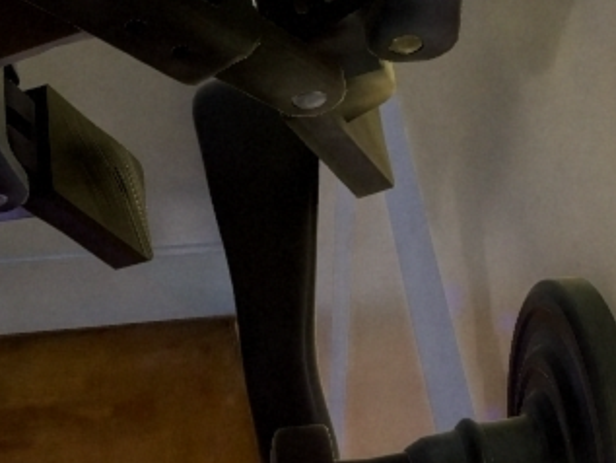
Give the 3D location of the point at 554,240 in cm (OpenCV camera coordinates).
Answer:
(4.4, 0.2, 24.2)

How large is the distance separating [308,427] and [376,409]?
0.287 m

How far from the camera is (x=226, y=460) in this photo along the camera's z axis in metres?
1.328

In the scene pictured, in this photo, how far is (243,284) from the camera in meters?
0.246

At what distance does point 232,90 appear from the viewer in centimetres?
26.9

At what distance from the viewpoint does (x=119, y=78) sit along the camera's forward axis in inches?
47.83

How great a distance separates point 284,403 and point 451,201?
11.1cm

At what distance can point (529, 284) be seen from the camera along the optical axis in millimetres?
263

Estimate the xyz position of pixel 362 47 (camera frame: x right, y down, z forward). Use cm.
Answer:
(0.8, -2.8, 21.3)

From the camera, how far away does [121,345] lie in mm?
1424

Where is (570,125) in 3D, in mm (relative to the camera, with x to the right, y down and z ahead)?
(43, -18, 227)

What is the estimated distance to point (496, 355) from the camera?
0.974 feet

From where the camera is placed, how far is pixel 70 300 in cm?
140.9

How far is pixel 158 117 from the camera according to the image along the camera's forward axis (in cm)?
125.1
